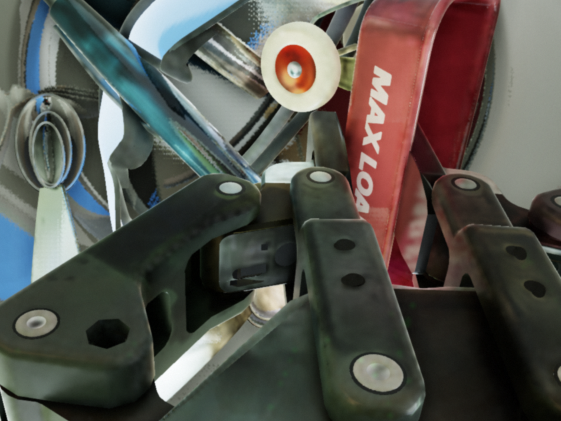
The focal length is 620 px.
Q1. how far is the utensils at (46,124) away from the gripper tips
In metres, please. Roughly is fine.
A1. 0.10

